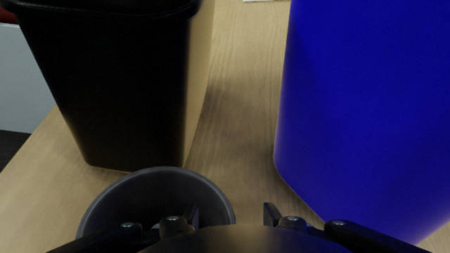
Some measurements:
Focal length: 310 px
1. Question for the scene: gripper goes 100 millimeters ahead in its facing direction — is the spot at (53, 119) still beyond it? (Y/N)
Y
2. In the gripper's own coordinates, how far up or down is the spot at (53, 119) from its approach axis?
up by 0.065 meters
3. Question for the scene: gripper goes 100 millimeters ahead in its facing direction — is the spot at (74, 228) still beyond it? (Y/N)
N
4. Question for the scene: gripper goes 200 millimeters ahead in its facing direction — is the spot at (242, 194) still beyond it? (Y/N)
N
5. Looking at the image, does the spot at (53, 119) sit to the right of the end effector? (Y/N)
N
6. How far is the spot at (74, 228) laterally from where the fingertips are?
left by 0.124 meters
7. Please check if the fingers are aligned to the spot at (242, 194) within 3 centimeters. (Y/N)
Y
